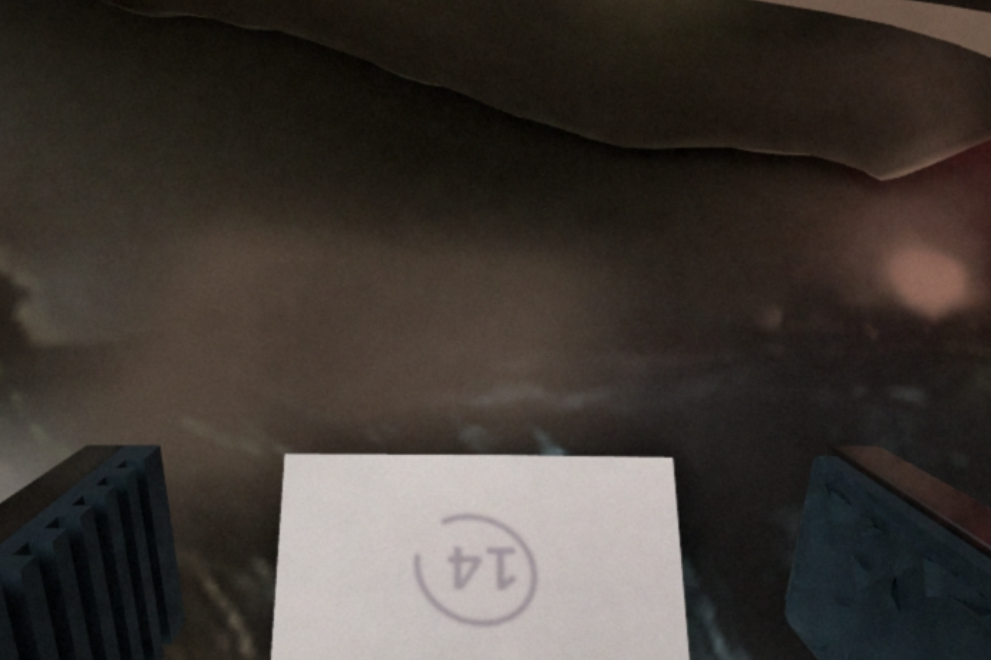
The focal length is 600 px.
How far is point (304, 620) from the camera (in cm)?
8.8
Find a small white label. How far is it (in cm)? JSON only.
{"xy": [420, 557], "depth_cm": 8.9}
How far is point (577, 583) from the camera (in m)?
0.088
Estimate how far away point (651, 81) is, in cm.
7.5
